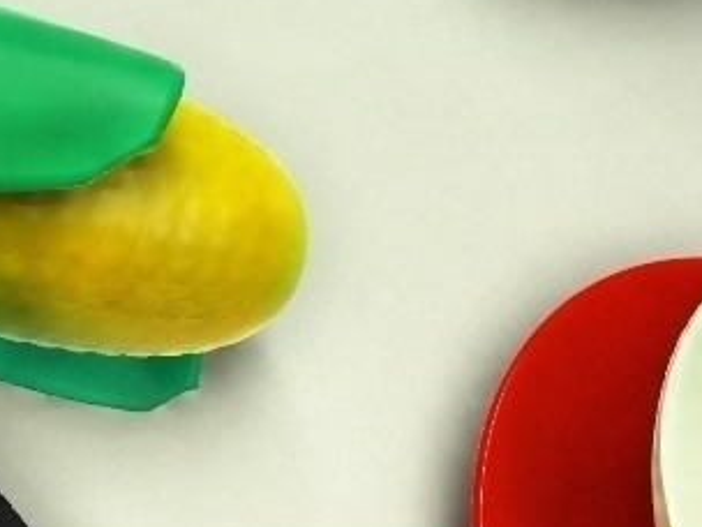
dist the surface at 490,327 to the surface at 271,364 ... 3.7 cm
the surface at 271,364 vs the surface at 280,236 nearer ... the surface at 280,236
sensor-to-surface at 148,431 distance ... 18.2 cm
direct distance the surface at 280,236–the surface at 536,350 ... 4.8 cm
the surface at 536,350 vs the surface at 118,209 nearer camera ... the surface at 118,209
